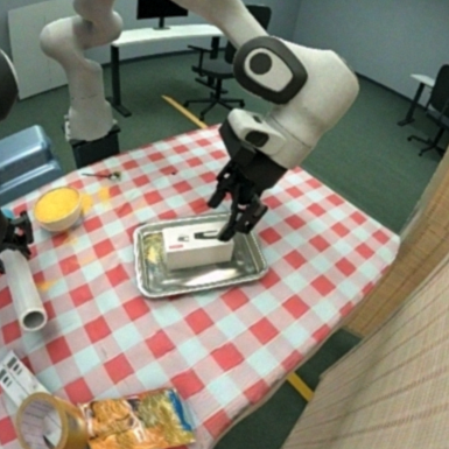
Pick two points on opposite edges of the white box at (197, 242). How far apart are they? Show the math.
Actual size ≈ 7.5 cm
Endpoints: (195, 225), (200, 264)
Apparent size = √((200 − 195)² + (264 − 225)²) = 39 px
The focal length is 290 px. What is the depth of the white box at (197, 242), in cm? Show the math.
Distance = focal length × actual size / apparent size = 290 × 7.5 / 39 = 55.8 cm
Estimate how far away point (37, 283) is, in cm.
44.1
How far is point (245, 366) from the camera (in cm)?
43.0
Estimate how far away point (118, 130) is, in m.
0.834
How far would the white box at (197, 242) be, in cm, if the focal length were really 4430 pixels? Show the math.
Distance = focal length × actual size / apparent size = 4430 × 7.5 / 39 = 851.9 cm
